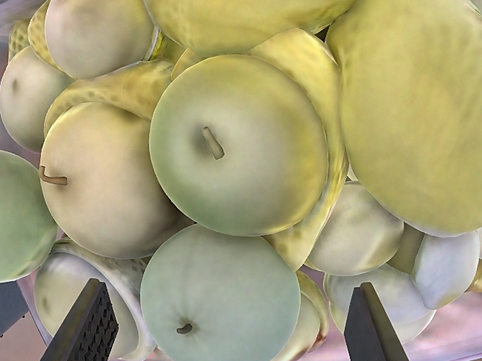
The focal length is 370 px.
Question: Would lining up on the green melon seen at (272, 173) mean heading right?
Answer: yes

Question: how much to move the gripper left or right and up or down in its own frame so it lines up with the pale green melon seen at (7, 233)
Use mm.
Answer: 146 millimetres left / 24 millimetres down

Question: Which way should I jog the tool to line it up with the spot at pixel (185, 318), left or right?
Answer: left

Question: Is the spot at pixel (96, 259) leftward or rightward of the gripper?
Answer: left

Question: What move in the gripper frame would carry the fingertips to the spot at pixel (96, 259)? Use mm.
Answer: 96 millimetres left / 54 millimetres down / 94 millimetres forward

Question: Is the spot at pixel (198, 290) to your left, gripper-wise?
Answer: yes

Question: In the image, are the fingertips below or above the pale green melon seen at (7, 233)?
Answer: below

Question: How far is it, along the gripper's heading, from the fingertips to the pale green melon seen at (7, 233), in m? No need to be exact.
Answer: 0.07 metres

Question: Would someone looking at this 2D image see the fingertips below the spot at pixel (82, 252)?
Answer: yes

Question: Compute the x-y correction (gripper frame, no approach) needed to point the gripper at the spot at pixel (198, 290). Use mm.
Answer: 20 millimetres left / 37 millimetres down

